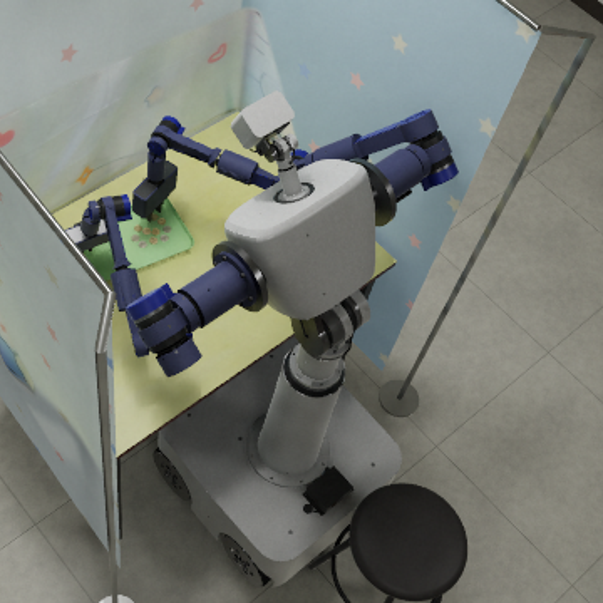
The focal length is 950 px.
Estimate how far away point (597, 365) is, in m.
3.457
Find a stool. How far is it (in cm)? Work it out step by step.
Position in the image: (387, 528)
Opposite edges: (352, 516), (446, 592)
Size in the image = sqrt((446 - 352)**2 + (592 - 516)**2) = 121 px
Physical size ~ 31.0 cm
Distance from the camera = focal length * physical size / size in the image = 950 * 31.0 / 121 = 243.4 cm
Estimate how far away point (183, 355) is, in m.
1.902
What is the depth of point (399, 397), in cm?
328.5
